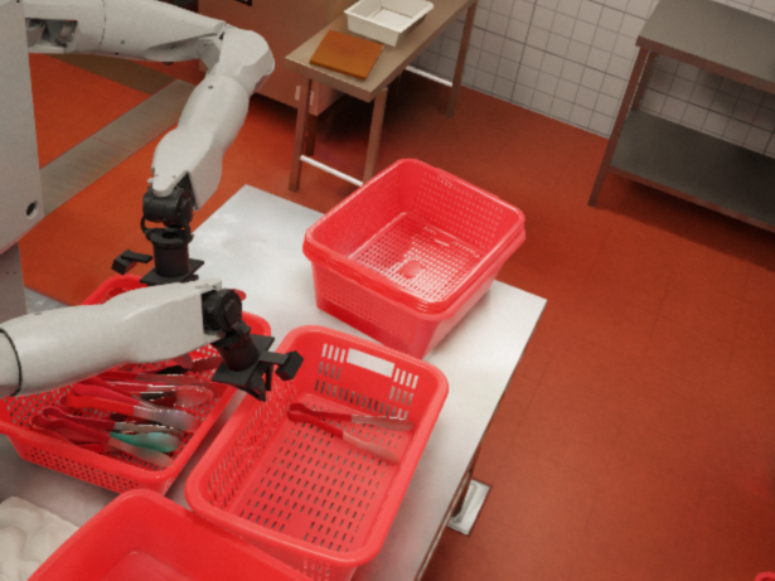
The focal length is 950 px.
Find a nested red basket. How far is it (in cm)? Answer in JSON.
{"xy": [508, 221], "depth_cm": 215.3}
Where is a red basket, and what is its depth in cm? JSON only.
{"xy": [363, 542], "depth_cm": 162.6}
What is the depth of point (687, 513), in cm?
289.0
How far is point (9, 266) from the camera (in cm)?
171.3
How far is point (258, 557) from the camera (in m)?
1.44
